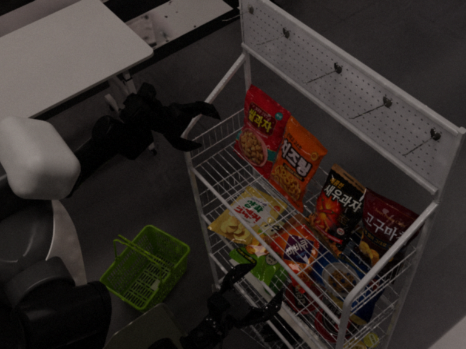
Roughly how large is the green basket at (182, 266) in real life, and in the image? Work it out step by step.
Real span ≈ 35.1 cm
Edges: (121, 299), (165, 232)
Span in pixels = sqrt((165 - 121)^2 + (299 - 232)^2) = 80 px
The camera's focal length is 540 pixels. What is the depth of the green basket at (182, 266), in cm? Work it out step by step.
Depth = focal length * real span / span in pixels = 540 * 35.1 / 80 = 236.9 cm
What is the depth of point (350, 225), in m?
1.425
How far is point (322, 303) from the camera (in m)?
1.389
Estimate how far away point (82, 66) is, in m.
2.449
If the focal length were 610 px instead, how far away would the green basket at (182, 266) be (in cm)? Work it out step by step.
Depth = focal length * real span / span in pixels = 610 * 35.1 / 80 = 267.6 cm
